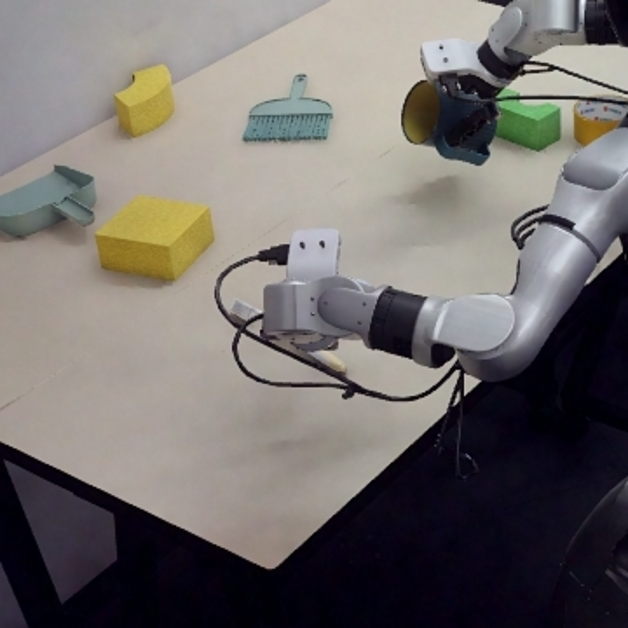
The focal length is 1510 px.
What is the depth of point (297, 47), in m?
2.344
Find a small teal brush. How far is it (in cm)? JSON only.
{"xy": [285, 109], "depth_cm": 214.7}
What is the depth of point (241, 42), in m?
2.346
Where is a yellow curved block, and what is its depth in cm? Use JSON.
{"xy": [133, 103], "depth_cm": 208.3}
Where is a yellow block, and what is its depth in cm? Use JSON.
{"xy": [138, 238], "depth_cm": 178.2}
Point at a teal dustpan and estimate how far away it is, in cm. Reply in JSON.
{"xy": [67, 185], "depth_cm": 199.1}
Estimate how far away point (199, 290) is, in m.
1.776
